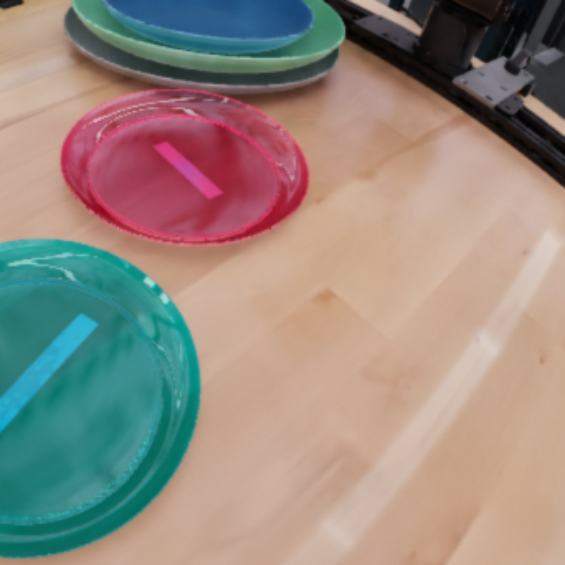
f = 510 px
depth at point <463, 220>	14.2 inches
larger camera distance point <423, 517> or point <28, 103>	point <28, 103>
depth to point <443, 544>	8.2 inches
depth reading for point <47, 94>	13.4 inches
